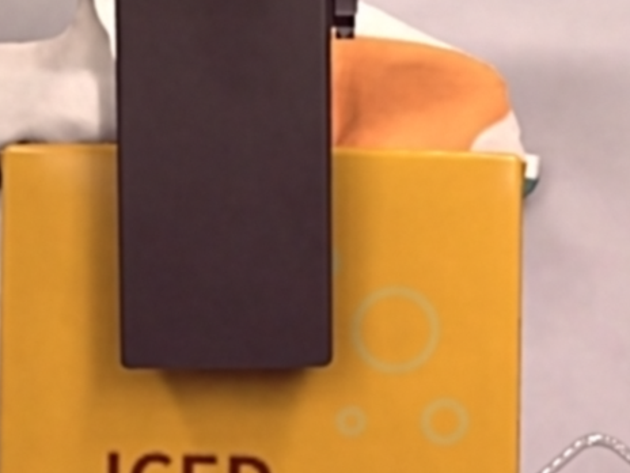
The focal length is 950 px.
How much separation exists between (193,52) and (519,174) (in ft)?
0.14

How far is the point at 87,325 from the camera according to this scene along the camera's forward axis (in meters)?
0.12

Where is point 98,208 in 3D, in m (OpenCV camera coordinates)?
(-0.026, -0.003, 0.115)

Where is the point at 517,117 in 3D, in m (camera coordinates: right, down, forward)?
(0.101, -0.059, 0.467)

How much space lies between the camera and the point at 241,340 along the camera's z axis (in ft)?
0.34

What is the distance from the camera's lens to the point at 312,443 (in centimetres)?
11.3

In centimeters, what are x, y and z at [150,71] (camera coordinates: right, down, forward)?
(-1.8, -1.8, 10.2)

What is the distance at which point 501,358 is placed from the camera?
114mm

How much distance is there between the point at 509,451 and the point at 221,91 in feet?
0.18

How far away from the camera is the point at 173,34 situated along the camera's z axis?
0.334ft

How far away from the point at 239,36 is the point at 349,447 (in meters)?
0.05

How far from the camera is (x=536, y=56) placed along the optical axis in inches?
19.98

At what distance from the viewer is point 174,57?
0.10 meters

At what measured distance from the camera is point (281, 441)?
11.4cm

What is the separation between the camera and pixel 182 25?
0.333 feet
